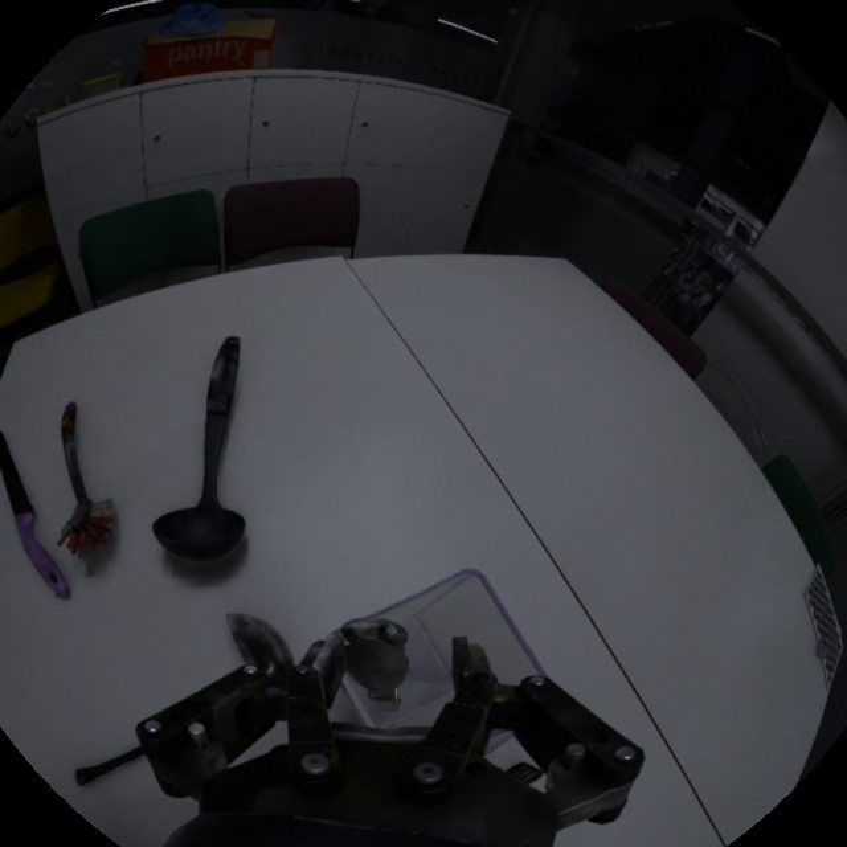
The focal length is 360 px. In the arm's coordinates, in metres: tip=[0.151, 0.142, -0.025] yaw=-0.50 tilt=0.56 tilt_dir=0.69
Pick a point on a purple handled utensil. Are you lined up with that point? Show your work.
Purple handled utensil: at (43, 556)
Going straight down, the gripper lands at: (382, 652)
Offset right in the image ≈ -0.379 m
Offset up in the image ≈ 0.009 m
Image right, in the arm's axes = (cos(yaw), sin(yaw)) = (cos(-0.50), sin(-0.50)) = (0.878, -0.479)
Image up, in the arm's axes = (-sin(yaw), cos(yaw)) = (0.479, 0.878)
Move = offset right * image right + offset up * image up = -0.379 * (0.878, -0.479) + 0.009 * (0.479, 0.878) = (-0.328, 0.189) m
New position = tip + move = (0.151, 0.142) + (-0.328, 0.189) = (-0.177, 0.331) m
Distance to move = sqrt((-0.328)^2 + 0.189^2) = 0.379 m
Lined up (within 0.02 m)? 0.379 >= 0.02, so no
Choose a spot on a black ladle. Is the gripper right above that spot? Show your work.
Black ladle: at (209, 522)
Going straight down, the gripper lands at: (382, 652)
Offset right in the image ≈ -0.179 m
Offset up in the image ≈ 0.112 m
Image right, in the arm's axes = (cos(yaw), sin(yaw)) = (cos(-0.50), sin(-0.50)) = (0.878, -0.479)
Image up, in the arm's axes = (-sin(yaw), cos(yaw)) = (0.479, 0.878)
Move = offset right * image right + offset up * image up = -0.179 * (0.878, -0.479) + 0.112 * (0.479, 0.878) = (-0.104, 0.184) m
New position = tip + move = (0.151, 0.142) + (-0.104, 0.184) = (0.047, 0.326) m
Distance to move = sqrt((-0.104)^2 + 0.184^2) = 0.211 m
Lined up (within 0.02 m)? 0.211 >= 0.02, so no
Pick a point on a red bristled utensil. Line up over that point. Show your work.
Red bristled utensil: at (97, 524)
Going straight down, the gripper lands at: (382, 652)
Offset right in the image ≈ -0.293 m
Offset up in the image ≈ 0.065 m
Image right, in the arm's axes = (cos(yaw), sin(yaw)) = (cos(-0.50), sin(-0.50)) = (0.878, -0.479)
Image up, in the arm's axes = (-sin(yaw), cos(yaw)) = (0.479, 0.878)
Move = offset right * image right + offset up * image up = -0.293 * (0.878, -0.479) + 0.065 * (0.479, 0.878) = (-0.226, 0.197) m
New position = tip + move = (0.151, 0.142) + (-0.226, 0.197) = (-0.075, 0.339) m
Distance to move = sqrt((-0.226)^2 + 0.197^2) = 0.300 m
Lined up already (within 0.02 m)? 0.300 >= 0.02, so no
